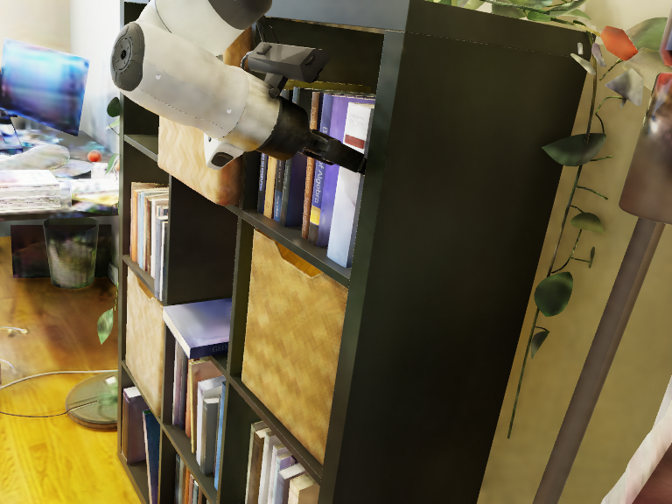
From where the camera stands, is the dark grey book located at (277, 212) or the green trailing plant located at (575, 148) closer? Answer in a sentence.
Depth-wise, of the dark grey book located at (277, 212) and the green trailing plant located at (575, 148), the nearer is the green trailing plant.
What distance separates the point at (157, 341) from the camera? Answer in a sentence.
Measured from the camera, the point at (157, 341) is 156.7 centimetres away.
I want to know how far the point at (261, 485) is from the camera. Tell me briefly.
The scene depth at the point at (261, 485) is 124.0 centimetres.
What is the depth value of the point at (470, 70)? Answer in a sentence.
The distance from the camera to the point at (470, 70) is 78.9 centimetres.
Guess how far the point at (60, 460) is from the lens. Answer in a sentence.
The point at (60, 460) lies at roughly 195.6 centimetres from the camera.
